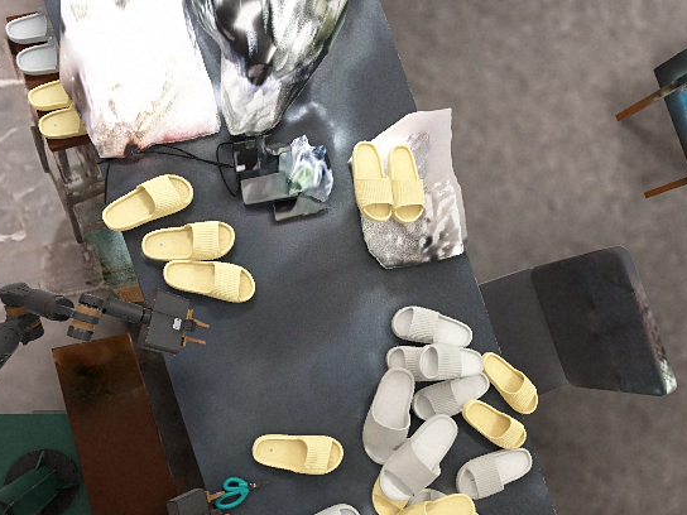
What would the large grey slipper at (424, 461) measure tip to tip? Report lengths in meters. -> 0.28 m
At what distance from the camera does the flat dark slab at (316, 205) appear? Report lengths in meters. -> 1.44 m
